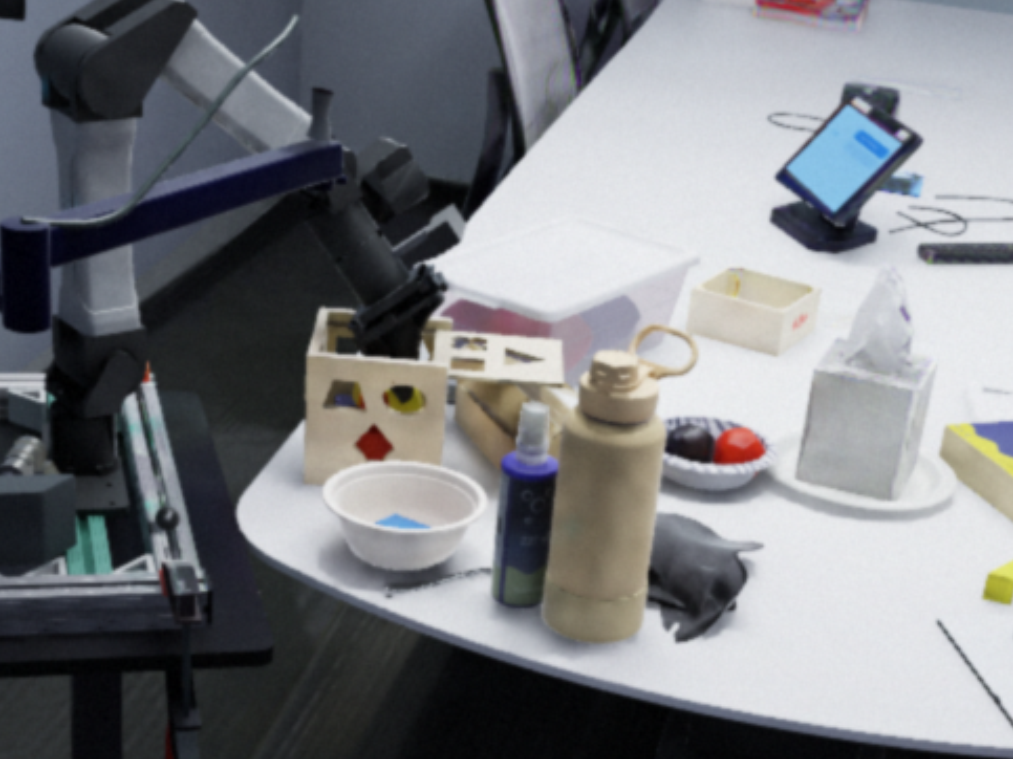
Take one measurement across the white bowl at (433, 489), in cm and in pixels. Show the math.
Physical size ≈ 13.8 cm
Opposite edges: (335, 515), (484, 515)
Size in pixels = 484 - 335 = 149 px
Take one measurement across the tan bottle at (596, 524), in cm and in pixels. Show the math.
Physical size ≈ 9.0 cm
Opposite edges: (551, 520), (653, 531)
Size in pixels = √((653 - 551)² + (531 - 520)²) = 103 px
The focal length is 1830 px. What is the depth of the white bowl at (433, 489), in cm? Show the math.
Distance from the camera = focal length · physical size / size in pixels = 1830 · 13.8 / 149 = 169.5 cm
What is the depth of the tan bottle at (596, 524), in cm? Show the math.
Distance from the camera = focal length · physical size / size in pixels = 1830 · 9.0 / 103 = 159.9 cm
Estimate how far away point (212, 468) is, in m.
1.876
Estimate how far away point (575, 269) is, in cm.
218.0
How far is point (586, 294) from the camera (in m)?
2.090
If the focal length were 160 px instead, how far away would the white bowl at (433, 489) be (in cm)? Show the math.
Distance from the camera = focal length · physical size / size in pixels = 160 · 13.8 / 149 = 14.8 cm
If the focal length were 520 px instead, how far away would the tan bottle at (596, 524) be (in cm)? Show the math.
Distance from the camera = focal length · physical size / size in pixels = 520 · 9.0 / 103 = 45.4 cm
